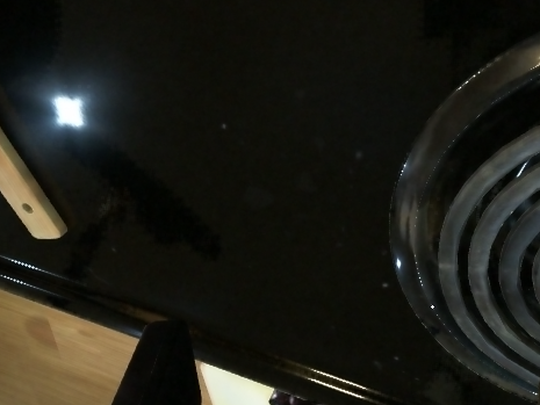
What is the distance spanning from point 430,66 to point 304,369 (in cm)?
18.6

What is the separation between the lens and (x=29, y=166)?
29.1 cm

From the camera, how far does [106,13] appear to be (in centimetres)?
21.5

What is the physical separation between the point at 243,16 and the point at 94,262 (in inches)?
7.51

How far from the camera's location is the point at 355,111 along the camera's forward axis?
7.48 inches

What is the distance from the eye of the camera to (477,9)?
153mm

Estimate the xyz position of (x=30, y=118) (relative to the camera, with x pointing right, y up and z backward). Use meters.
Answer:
(-0.122, 0.043, -0.270)

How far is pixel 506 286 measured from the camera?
0.185 meters

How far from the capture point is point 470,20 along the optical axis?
6.10 inches

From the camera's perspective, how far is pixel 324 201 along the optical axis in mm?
219

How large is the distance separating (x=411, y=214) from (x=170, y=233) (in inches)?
5.31

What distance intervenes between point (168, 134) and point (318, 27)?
0.302 feet

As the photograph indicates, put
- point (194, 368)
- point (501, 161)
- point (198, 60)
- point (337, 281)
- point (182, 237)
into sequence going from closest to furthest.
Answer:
point (194, 368) → point (501, 161) → point (198, 60) → point (337, 281) → point (182, 237)

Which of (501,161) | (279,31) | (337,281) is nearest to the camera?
(501,161)

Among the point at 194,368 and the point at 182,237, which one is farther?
the point at 182,237

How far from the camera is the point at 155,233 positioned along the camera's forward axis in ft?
0.912

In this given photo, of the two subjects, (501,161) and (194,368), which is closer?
(194,368)

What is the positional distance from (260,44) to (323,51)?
0.026 meters

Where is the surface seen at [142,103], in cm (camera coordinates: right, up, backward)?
(-5.7, 4.5, -23.4)

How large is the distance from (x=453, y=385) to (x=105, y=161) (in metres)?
0.212

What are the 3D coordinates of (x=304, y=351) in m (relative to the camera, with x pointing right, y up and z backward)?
(0.020, -0.083, -0.277)

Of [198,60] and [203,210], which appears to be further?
[203,210]

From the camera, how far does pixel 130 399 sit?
69 millimetres
